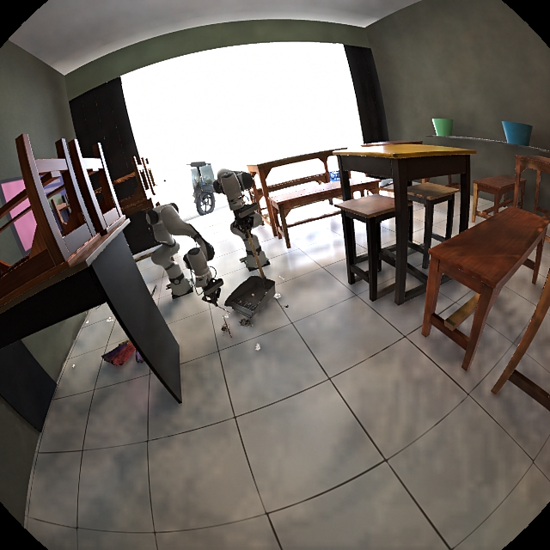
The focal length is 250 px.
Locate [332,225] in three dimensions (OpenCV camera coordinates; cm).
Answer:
(55.7, -48.2, 231.8)

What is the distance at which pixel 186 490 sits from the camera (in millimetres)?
571

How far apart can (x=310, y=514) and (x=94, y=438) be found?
39.23 inches

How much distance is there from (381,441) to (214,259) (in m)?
1.936

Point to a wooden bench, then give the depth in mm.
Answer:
(480, 265), 614 mm

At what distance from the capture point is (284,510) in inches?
19.29

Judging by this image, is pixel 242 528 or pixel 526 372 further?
pixel 526 372

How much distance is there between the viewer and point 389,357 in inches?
35.89

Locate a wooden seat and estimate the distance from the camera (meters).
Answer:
(382, 211), 1.003 meters

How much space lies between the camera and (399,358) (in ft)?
2.929

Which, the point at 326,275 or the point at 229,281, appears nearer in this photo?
the point at 326,275

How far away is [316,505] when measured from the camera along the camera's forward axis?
1.602 feet

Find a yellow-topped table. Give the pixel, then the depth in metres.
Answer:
(391, 165), 0.876 metres

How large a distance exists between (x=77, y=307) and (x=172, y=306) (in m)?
1.036

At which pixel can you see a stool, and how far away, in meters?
(444, 192), 1.150 meters

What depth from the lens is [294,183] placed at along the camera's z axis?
2.701 meters

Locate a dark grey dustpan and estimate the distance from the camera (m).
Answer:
(259,288), 1.530 m

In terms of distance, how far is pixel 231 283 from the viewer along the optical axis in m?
1.751

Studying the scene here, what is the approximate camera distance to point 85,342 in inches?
56.74

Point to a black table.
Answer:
(25,394)

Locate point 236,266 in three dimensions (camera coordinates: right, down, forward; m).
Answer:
(-0.309, -0.066, 1.966)

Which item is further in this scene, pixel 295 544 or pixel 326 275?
pixel 326 275

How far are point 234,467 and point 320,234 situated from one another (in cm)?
192.9
